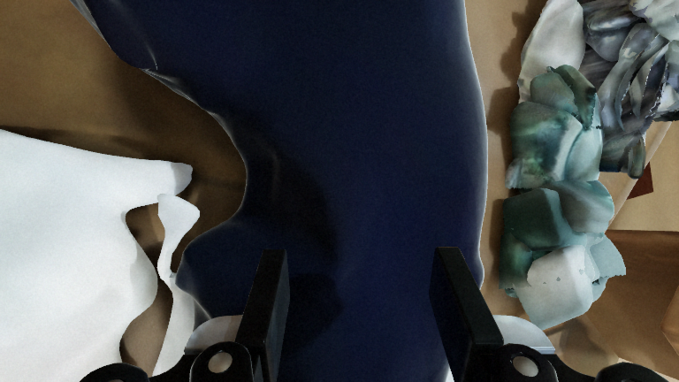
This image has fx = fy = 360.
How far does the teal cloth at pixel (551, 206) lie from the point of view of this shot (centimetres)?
Looking through the camera, the teal cloth at pixel (551, 206) is about 24.9 centimetres away.

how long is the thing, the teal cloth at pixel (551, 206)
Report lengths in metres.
The object referred to as the teal cloth at pixel (551, 206) is roughly 0.175 metres long.

